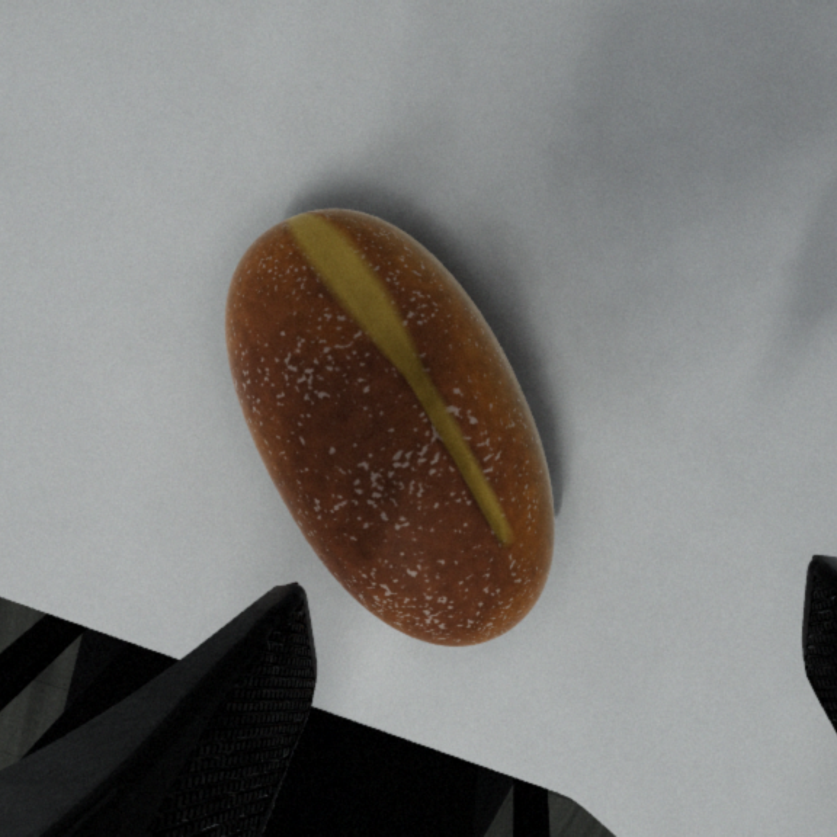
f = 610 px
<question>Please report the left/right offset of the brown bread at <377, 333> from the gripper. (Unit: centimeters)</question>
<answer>left: 3.6 cm</answer>
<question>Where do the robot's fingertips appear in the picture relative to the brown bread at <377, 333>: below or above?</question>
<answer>below</answer>
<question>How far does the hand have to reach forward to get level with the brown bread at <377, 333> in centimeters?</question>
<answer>3.2 cm</answer>
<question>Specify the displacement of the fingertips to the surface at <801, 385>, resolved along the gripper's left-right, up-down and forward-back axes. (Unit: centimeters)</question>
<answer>right: 7.4 cm, up: 2.2 cm, forward: 7.4 cm</answer>
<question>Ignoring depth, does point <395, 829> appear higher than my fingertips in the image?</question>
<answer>no</answer>
